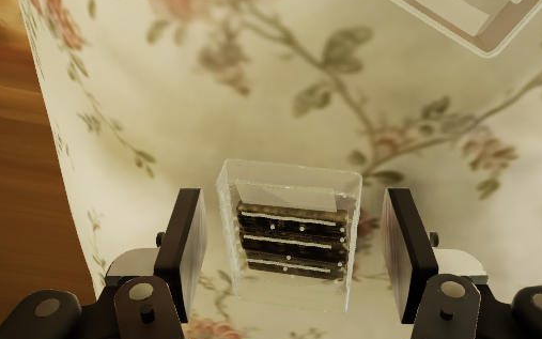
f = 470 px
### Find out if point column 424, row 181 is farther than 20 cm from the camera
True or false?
False

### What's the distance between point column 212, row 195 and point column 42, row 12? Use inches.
About 3.2 in

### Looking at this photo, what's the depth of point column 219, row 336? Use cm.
About 23.3 cm

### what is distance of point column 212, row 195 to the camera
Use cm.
About 16.6 cm

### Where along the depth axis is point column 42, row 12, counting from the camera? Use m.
About 0.152 m

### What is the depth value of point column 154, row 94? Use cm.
About 14.4 cm

